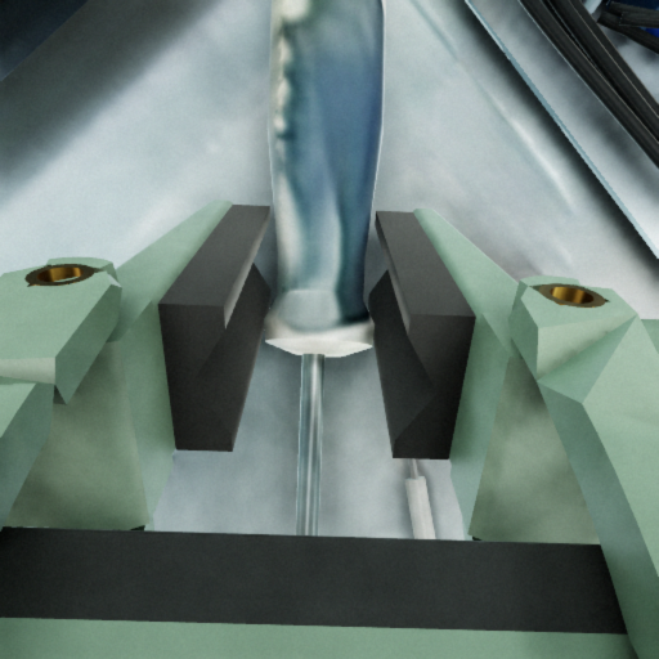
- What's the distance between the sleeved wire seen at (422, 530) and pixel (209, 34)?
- 13.2 centimetres
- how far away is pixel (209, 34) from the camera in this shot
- 12.9 centimetres
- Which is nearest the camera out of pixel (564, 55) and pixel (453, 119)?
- Pixel (564, 55)
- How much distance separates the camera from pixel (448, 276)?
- 6.9 centimetres
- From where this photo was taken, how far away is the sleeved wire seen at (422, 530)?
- 10.9 centimetres
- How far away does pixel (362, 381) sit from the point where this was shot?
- 11.7 centimetres
